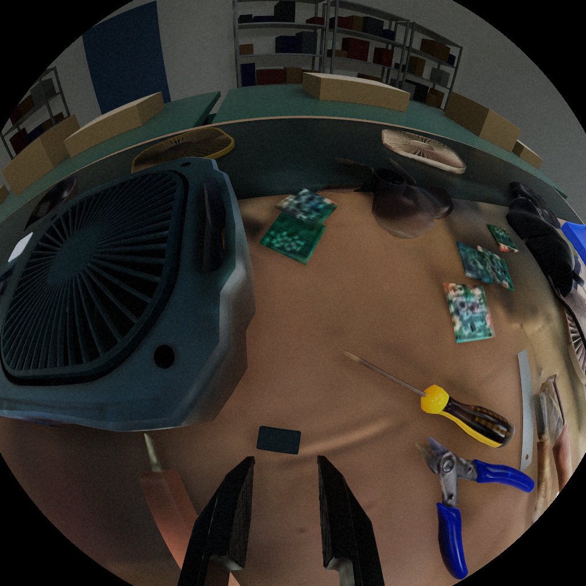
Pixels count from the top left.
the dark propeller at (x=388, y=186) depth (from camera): 0.190 m
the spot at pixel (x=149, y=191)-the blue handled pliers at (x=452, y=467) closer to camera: the blue handled pliers at (x=452, y=467)
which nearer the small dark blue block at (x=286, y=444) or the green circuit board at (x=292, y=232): the small dark blue block
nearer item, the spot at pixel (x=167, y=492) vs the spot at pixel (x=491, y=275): the spot at pixel (x=167, y=492)
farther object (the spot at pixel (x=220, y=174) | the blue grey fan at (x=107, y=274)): the spot at pixel (x=220, y=174)
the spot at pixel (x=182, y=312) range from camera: 0.080 m
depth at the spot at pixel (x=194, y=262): 0.092 m
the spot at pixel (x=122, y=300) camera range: 0.103 m
